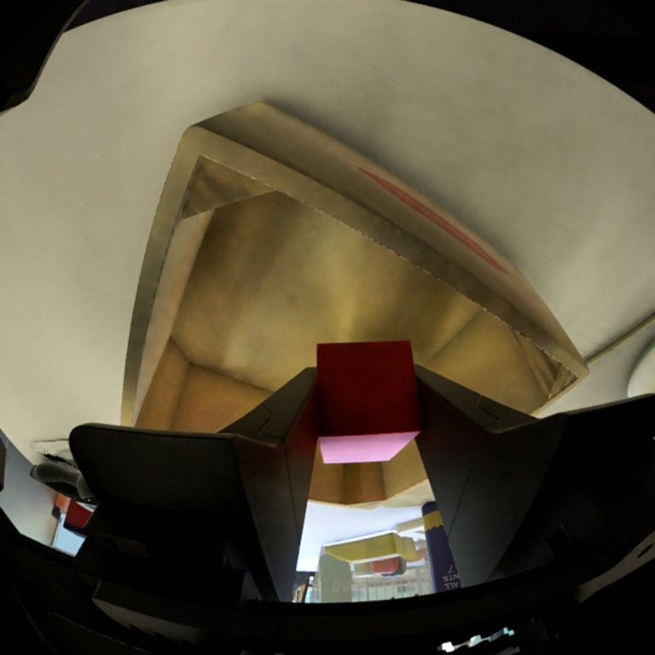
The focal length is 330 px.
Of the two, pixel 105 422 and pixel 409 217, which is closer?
pixel 409 217

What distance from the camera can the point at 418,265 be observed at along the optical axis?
0.201 ft

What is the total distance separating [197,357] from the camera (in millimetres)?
162

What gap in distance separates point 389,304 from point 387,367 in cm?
5.1

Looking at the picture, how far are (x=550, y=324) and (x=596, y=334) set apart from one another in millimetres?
128

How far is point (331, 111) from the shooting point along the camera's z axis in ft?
0.303

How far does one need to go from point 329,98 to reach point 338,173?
0.167ft

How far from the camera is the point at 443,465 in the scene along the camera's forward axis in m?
0.076

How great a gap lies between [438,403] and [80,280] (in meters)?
0.163

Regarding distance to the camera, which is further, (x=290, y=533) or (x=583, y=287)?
(x=583, y=287)

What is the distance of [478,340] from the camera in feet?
0.459

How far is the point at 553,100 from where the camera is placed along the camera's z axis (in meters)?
0.083

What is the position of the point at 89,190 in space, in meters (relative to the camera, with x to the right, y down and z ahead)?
(-0.096, -0.055, 0.103)

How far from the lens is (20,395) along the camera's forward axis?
0.201m

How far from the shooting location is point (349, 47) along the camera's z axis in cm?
7.8

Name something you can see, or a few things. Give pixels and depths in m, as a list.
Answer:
- red block [362, 381]: 0.094 m

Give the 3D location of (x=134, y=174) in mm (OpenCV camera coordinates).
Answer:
(-72, -57, 101)

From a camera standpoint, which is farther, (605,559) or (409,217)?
(409,217)
